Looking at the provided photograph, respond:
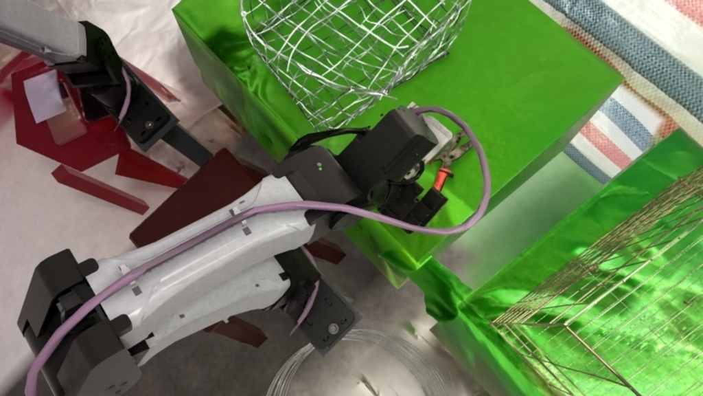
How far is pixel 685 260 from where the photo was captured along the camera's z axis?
67.2 cm

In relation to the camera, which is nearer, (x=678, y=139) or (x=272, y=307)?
(x=272, y=307)

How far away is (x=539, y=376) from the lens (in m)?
0.66

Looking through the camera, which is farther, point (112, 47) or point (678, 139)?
point (112, 47)

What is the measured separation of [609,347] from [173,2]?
1.39m

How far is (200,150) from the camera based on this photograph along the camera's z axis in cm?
111.7

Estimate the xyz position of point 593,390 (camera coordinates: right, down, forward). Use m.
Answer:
(0.318, 0.252, 0.649)

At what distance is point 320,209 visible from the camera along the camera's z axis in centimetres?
43.5

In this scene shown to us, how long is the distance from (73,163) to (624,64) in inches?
43.89

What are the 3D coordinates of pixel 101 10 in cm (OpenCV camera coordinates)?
(-75.6, -56.5, 149.1)

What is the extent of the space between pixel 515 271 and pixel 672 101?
0.51 metres

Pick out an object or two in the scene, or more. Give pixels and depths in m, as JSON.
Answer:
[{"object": "white paper", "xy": [47, 103], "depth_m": 1.044}, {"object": "wire cage", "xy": [491, 324], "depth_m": 0.671}, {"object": "silver wire mesh", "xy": [381, 93], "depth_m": 0.607}, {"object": "pinkish-beige phone", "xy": [68, 132], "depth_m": 1.023}, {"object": "green cloth-covered table", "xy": [620, 196], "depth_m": 0.704}, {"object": "red stool", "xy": [94, 150], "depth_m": 1.016}]

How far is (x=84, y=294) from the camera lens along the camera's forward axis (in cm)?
37.2

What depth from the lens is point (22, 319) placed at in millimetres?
401

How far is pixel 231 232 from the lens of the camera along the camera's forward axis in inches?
16.14

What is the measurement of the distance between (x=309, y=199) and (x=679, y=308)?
0.54 metres

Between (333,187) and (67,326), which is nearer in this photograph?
(67,326)

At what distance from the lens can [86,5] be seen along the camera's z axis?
1.50 metres
